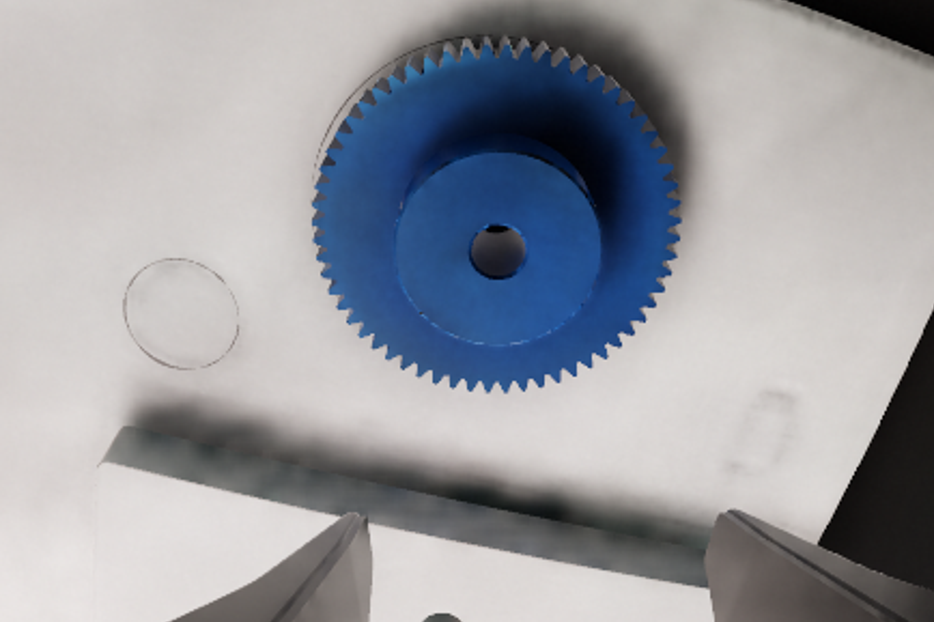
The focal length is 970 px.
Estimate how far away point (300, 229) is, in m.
0.170
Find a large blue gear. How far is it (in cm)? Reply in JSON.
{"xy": [558, 295], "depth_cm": 15.4}
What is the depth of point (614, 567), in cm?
19.0
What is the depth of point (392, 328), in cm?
16.8
